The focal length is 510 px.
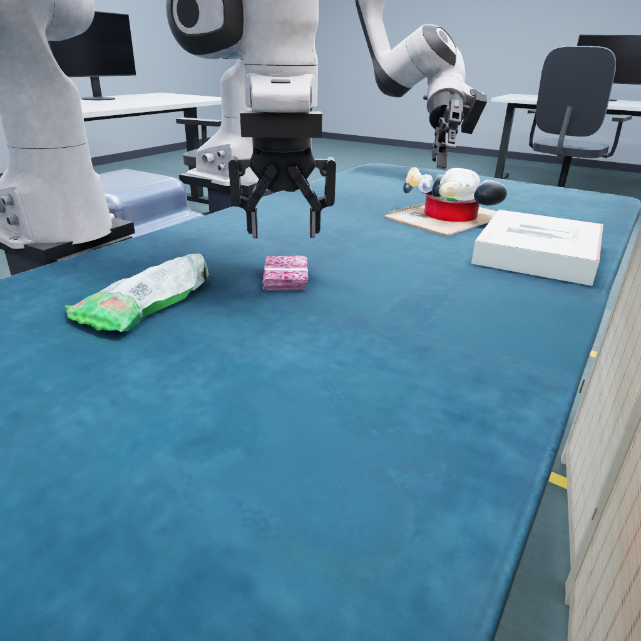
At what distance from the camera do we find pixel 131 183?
1.080m

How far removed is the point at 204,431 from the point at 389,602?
0.202m

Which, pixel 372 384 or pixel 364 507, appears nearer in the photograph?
pixel 364 507

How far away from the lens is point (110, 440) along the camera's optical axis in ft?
1.372

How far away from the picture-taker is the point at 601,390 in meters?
1.196

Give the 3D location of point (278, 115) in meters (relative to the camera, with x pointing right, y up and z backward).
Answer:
(-0.046, 0.225, -0.565)

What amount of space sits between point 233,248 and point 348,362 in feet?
1.237

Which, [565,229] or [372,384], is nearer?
[372,384]

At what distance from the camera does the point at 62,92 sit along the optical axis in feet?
2.374

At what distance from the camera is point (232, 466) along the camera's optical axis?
39.5 centimetres

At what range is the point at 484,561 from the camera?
12.85 inches

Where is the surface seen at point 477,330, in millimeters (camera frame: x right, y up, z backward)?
(185, -11, -603)

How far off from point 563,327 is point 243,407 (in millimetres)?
398

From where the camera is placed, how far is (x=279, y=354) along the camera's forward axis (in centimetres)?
54.3

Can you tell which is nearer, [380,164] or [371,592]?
[371,592]

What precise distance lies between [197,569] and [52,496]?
0.128m

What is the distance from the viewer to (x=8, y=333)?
569mm
